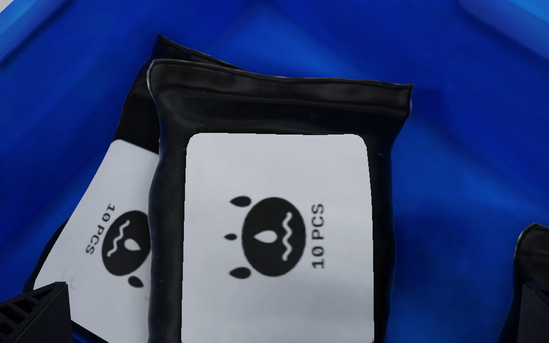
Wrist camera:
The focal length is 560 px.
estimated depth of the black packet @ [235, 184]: 16.7cm
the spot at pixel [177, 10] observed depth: 23.2cm
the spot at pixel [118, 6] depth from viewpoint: 21.6cm
